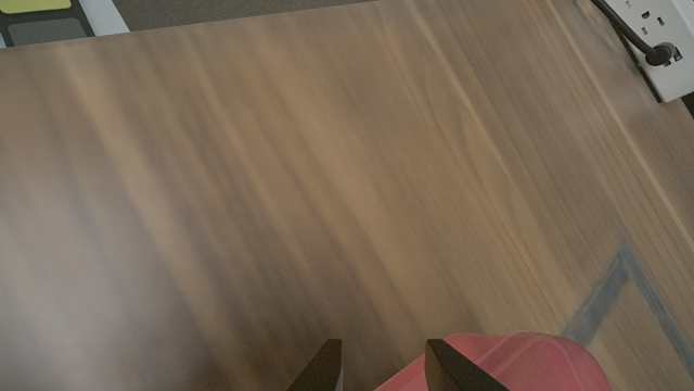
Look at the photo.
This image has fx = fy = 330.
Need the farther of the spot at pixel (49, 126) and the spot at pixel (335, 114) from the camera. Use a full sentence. Ranking the spot at pixel (49, 126) and the spot at pixel (335, 114) by depth, the farther comes out as the spot at pixel (335, 114).
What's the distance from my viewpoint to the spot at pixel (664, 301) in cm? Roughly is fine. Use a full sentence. The spot at pixel (664, 301) has a depth from the camera of 24 cm.
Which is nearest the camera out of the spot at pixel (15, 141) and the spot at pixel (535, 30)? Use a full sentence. Weighing the spot at pixel (15, 141) against the spot at pixel (535, 30) for camera distance, the nearer is the spot at pixel (15, 141).
